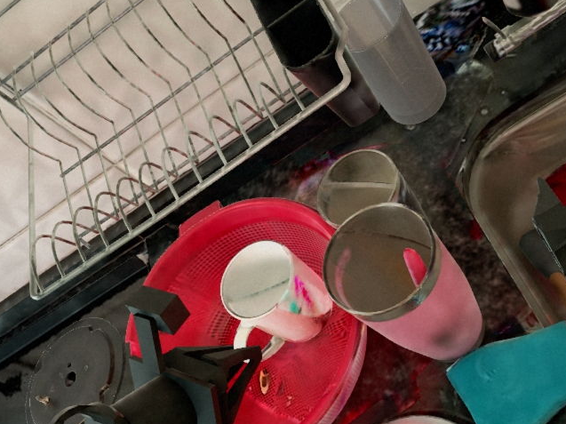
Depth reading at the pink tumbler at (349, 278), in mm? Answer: 541
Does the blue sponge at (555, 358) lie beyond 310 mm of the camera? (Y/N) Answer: Y
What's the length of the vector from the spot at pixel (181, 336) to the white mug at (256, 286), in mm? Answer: 107
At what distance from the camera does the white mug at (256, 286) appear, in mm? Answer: 685
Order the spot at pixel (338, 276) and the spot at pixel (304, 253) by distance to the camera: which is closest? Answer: spot at pixel (338, 276)
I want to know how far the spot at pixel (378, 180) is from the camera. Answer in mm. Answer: 654
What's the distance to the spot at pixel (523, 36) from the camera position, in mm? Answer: 669
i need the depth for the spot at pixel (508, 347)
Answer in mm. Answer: 559
